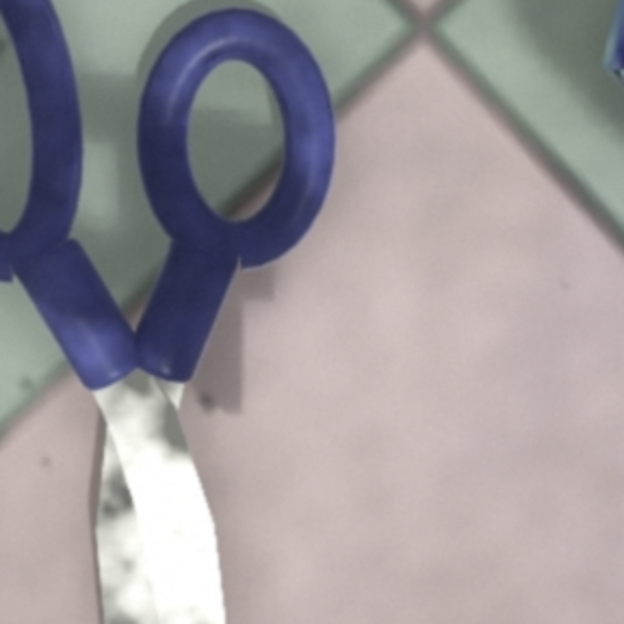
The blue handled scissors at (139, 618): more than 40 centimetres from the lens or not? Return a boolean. False
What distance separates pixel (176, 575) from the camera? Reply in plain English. The depth is 20.9 centimetres.
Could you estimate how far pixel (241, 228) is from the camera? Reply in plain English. It's roughly 19.7 centimetres from the lens.
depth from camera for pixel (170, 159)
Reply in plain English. Approximately 19.1 centimetres.
